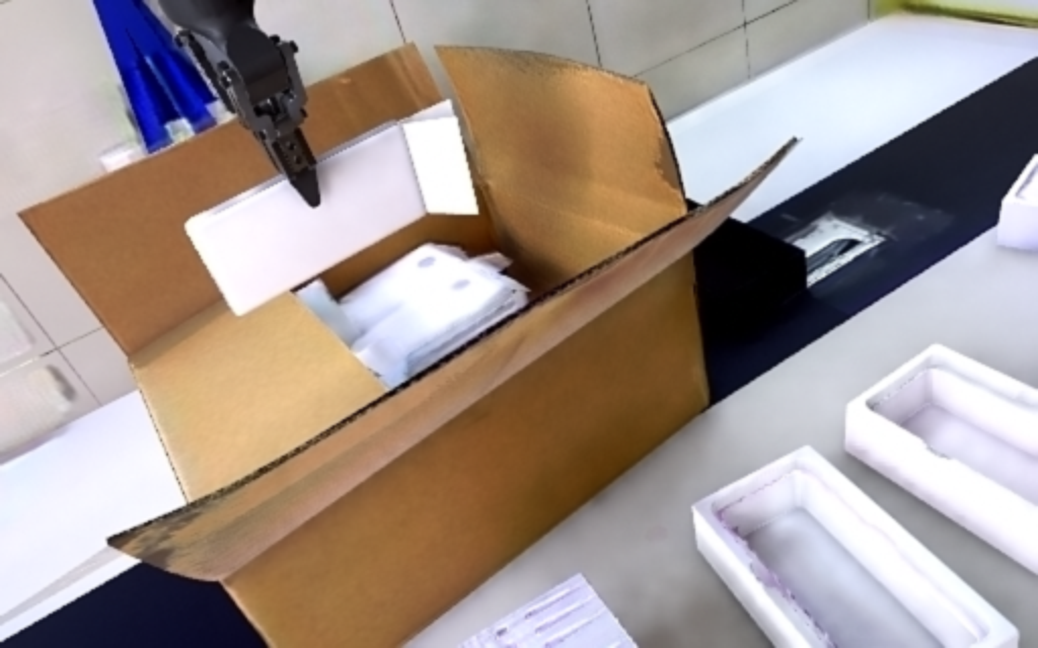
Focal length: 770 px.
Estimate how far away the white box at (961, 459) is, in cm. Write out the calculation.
True size ≈ 10.8 cm
Edges: (931, 506), (1014, 378)
Size in the image = √((1014 − 931)² + (506 − 378)²) = 153 px
Depth = focal length × true size / size in the image = 770 × 10.8 / 153 = 54.4 cm
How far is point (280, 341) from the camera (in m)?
0.604
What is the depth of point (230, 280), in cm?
49.4
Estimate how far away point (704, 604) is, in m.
0.514
